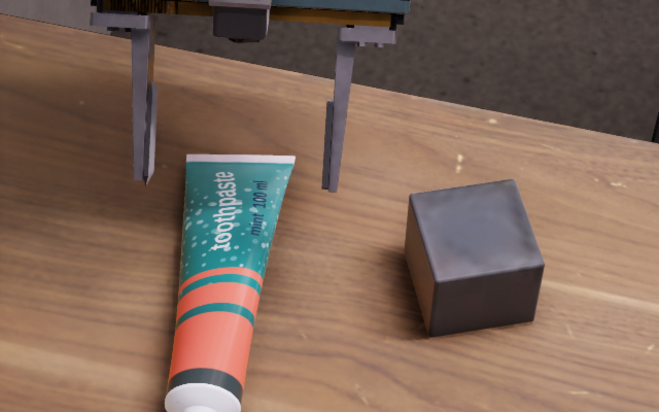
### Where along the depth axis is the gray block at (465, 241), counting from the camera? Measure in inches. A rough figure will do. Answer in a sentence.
The image puts the gray block at (465, 241) at a depth of 35 inches.

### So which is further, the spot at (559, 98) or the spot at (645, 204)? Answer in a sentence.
Of the spot at (559, 98) and the spot at (645, 204), the more remote from the camera is the spot at (559, 98).

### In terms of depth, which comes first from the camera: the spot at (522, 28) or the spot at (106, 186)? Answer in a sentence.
In this photo, of the spot at (522, 28) and the spot at (106, 186), the one closer to the camera is the spot at (106, 186).

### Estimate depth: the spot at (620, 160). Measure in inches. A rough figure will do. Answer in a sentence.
From the lens, the spot at (620, 160) is about 39 inches away.

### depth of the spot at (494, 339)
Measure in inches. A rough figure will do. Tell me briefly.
The scene depth at the spot at (494, 339) is 36 inches.

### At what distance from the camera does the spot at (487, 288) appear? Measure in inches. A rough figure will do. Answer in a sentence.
In this image, the depth of the spot at (487, 288) is roughly 35 inches.

